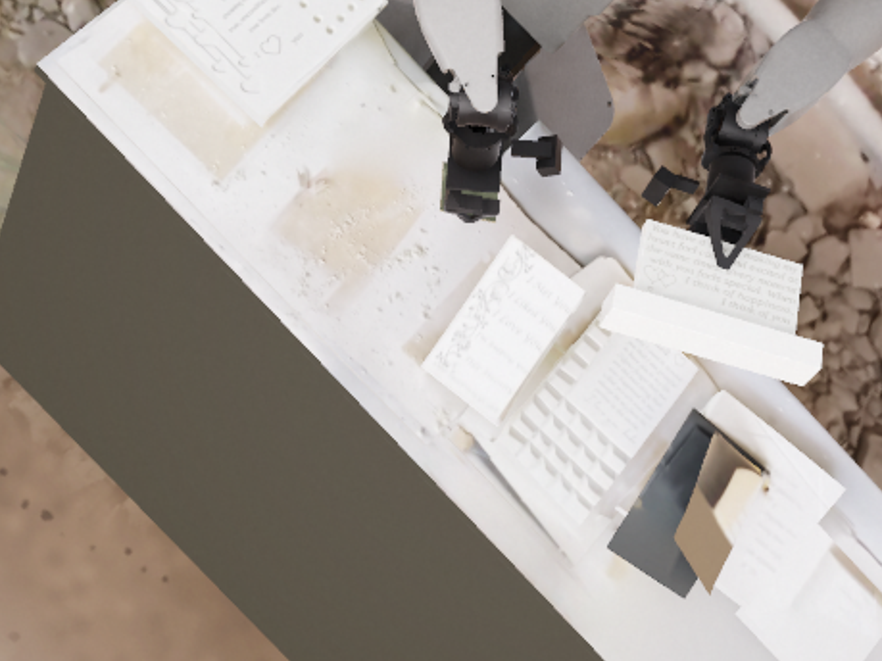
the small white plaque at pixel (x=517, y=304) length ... 0.2 metres
